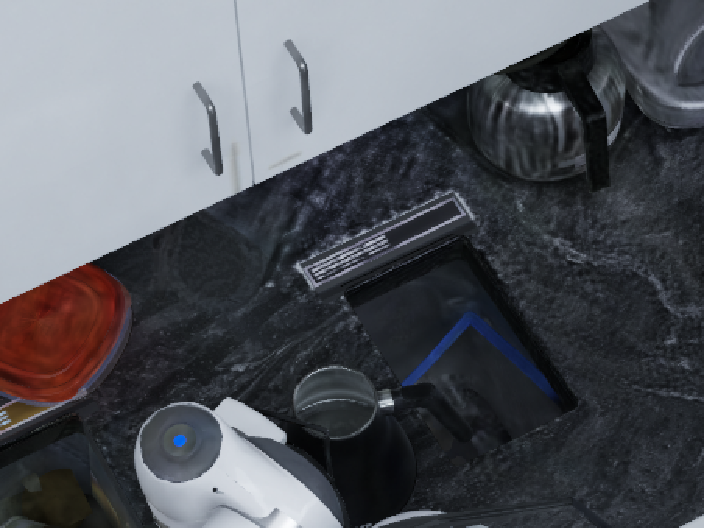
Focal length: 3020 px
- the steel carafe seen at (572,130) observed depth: 3.06 meters.
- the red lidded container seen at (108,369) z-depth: 2.99 meters.
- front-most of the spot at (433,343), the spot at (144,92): The spot at (144,92).
